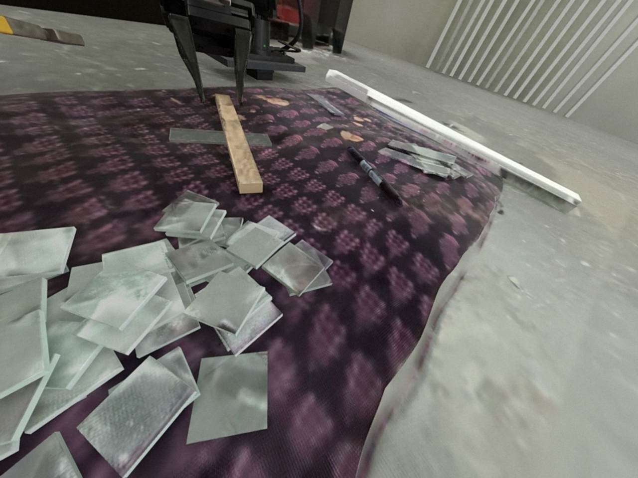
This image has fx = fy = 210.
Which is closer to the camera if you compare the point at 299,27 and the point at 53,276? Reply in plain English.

In the comparison between the point at 299,27 and the point at 53,276, the closer to the camera is the point at 53,276.

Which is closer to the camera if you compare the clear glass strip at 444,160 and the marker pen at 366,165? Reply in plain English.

In the comparison between the clear glass strip at 444,160 and the marker pen at 366,165, the closer to the camera is the marker pen.

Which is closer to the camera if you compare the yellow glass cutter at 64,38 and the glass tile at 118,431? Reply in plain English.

In the comparison between the yellow glass cutter at 64,38 and the glass tile at 118,431, the closer to the camera is the glass tile.

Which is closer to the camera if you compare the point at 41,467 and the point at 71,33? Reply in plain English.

In the comparison between the point at 41,467 and the point at 71,33, the closer to the camera is the point at 41,467.

